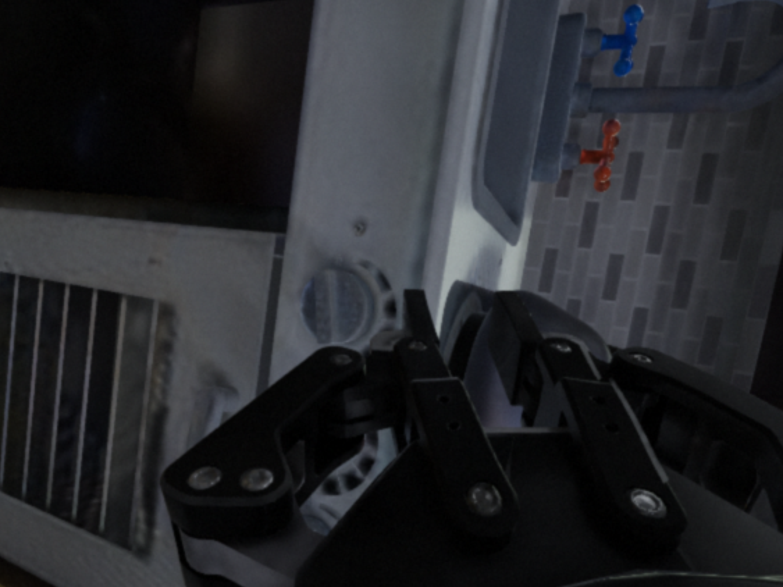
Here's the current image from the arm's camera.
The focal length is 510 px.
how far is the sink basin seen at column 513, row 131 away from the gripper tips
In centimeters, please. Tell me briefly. roughly 29.5 centimeters
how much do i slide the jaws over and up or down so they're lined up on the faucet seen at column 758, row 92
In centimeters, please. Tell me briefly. Just 24.6 centimeters right and 5.9 centimeters up.
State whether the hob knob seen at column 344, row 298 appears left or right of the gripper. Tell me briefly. Should be left.
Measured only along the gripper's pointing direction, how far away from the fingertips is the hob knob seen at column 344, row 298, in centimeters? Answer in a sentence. That'd be 8.8 centimeters.
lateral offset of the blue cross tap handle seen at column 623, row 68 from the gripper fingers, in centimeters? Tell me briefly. 16.7 centimeters right or so.
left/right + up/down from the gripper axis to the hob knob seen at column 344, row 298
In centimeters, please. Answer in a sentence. Move 4.2 centimeters left and 3.1 centimeters down.
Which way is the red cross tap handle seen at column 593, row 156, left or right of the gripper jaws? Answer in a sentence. The answer is right.
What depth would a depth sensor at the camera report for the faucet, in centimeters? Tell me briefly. About 35.6 centimeters.
